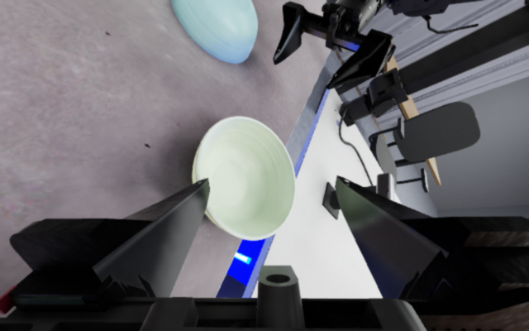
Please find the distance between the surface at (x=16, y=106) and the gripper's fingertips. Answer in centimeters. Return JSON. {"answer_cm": 19.8}
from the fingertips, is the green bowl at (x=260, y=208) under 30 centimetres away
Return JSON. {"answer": true}
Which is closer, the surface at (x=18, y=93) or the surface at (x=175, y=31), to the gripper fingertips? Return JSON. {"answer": "surface at (x=18, y=93)"}
